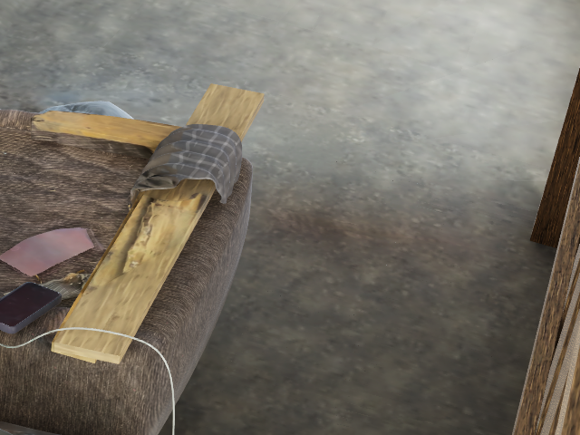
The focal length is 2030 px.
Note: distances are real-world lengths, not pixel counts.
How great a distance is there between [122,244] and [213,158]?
0.34m

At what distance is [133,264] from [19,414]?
1.127 ft

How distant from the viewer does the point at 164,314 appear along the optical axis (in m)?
3.75

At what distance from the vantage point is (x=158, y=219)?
3.87 meters

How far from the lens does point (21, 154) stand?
419.1 centimetres

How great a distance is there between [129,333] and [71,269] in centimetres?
35.2

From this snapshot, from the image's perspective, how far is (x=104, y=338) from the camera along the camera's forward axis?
3535 mm

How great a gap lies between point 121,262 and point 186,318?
16.4 cm

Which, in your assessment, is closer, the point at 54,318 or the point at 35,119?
the point at 54,318

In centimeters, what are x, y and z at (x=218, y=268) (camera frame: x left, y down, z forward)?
(13.9, 10.0, 397.4)

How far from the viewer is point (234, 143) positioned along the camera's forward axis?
13.485 feet

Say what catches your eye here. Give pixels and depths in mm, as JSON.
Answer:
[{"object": "pink sheet", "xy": [59, 242], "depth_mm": 3925}, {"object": "grey rag", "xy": [220, 152], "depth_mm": 4049}, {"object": "phone", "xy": [26, 301], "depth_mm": 3654}]

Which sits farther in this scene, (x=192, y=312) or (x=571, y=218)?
(x=571, y=218)

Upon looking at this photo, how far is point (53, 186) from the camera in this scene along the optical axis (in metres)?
4.11

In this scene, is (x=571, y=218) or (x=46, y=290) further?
(x=571, y=218)

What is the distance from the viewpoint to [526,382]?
142.95 inches

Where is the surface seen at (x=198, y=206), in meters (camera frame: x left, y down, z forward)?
(0.176, -0.022, 3.918)

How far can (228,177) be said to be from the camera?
404.3 cm
